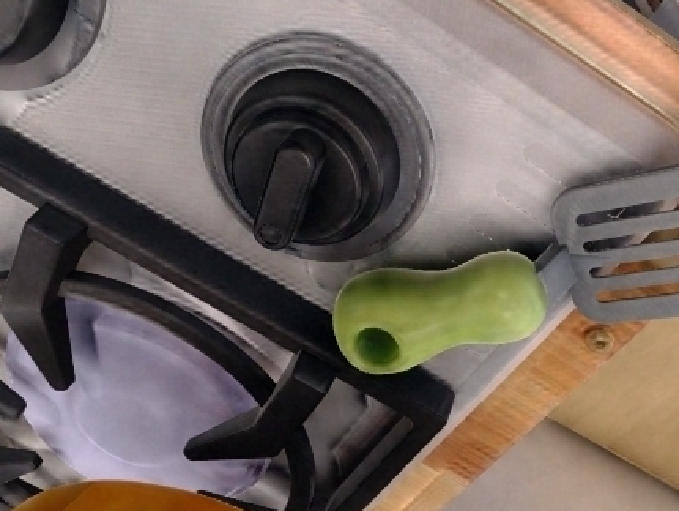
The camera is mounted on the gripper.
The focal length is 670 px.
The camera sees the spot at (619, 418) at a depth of 28.6 cm.
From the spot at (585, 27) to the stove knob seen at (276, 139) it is 6.2 cm.
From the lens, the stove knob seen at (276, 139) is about 12.8 cm away.
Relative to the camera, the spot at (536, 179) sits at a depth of 13.3 cm.
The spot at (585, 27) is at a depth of 12.9 cm.
